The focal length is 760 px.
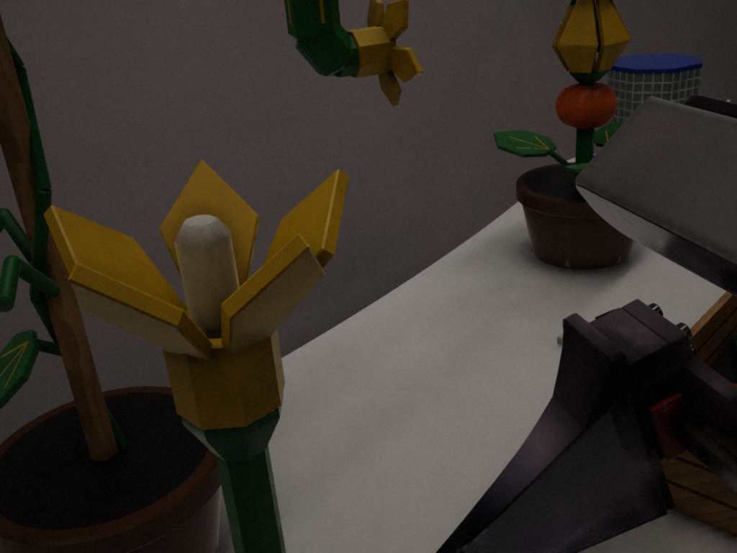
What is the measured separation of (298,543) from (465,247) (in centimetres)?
29.2

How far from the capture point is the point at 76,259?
10.5 centimetres

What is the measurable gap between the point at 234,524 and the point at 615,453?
0.394 ft

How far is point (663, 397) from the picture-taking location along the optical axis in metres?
0.21

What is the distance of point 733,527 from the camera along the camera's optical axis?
27.1 centimetres

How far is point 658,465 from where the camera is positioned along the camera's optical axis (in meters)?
0.21

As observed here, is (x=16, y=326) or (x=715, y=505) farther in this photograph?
(x=16, y=326)

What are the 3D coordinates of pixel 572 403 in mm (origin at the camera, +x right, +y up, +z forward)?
(56, -35, 206)

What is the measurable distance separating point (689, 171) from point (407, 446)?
22.7 centimetres

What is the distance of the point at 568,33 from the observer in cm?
44.1

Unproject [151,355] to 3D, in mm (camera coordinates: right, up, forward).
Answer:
(-220, -80, 764)

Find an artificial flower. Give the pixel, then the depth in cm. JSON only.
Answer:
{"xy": [246, 519], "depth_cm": 12.3}

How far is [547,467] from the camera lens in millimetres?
198

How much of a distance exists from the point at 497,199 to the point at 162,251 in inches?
24.75

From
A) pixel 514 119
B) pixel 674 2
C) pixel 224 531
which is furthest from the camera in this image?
pixel 674 2

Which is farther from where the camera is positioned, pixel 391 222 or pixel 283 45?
pixel 391 222

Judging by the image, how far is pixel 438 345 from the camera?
1.354 ft

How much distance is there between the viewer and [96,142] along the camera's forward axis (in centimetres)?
66.9

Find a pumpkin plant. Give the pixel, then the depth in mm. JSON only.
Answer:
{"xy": [555, 223], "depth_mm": 470}
